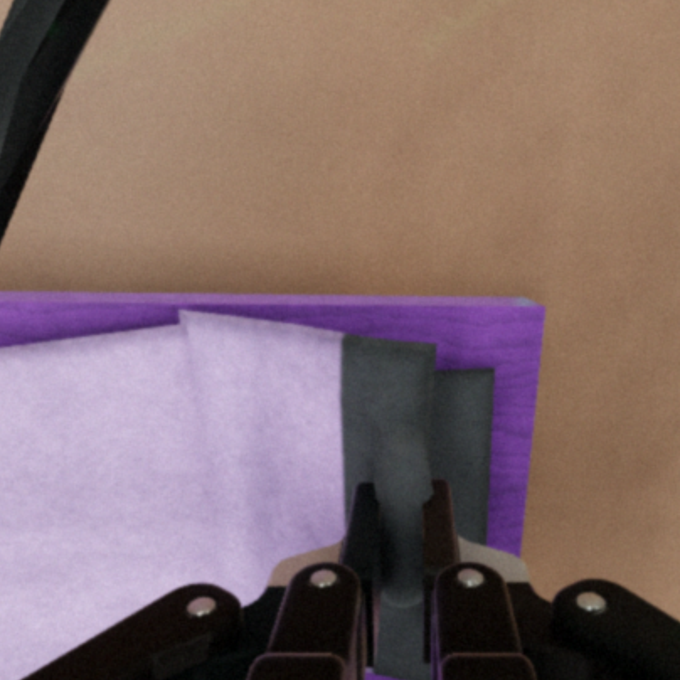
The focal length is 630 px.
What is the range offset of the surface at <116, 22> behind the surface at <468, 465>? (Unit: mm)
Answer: approx. 46 millimetres
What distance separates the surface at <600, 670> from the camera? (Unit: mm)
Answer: approx. 86 millimetres
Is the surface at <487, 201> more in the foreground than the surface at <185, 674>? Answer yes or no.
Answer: no
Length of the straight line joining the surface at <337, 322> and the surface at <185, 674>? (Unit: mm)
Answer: approx. 118 millimetres
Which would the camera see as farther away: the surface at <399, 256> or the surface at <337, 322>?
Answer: the surface at <399, 256>
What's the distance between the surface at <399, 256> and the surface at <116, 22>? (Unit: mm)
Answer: approx. 132 millimetres
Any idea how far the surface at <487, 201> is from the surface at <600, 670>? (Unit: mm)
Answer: approx. 217 millimetres
